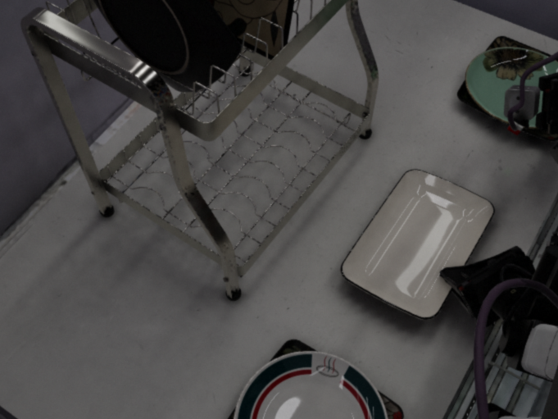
Input: In the actual world, the white rectangular plate at pixel column 384, row 269 is how far from the silver metal dish rack at pixel column 43, row 35? Answer in millimetres.
Output: Approx. 566 mm
Input: The silver metal dish rack at pixel column 43, row 35 vs the white rectangular plate at pixel column 384, row 269: is the first one nearer the camera? True or false?
Output: True
Input: What's the depth to pixel column 301, row 246? Answer in millimetres.
Output: Approx. 993 mm
Input: What's the distance to pixel column 313, row 51 from the camera position? Answer in millimetres.
Output: Approx. 1227 mm
Input: Please report the distance between the lens and pixel column 130, row 382. Answer in millimetres.
Output: Approx. 872 mm
Input: camera to pixel column 342, row 111 distance pls
Answer in millimetres.
Output: Approx. 1144 mm
Input: Answer this for the image: pixel column 190, row 110 closer to the camera than pixel column 242, row 317? True or false?
Output: False
Input: Checking: how far is pixel column 190, row 110 from pixel column 301, row 246? Answer in millimetres.
Output: Approx. 347 mm
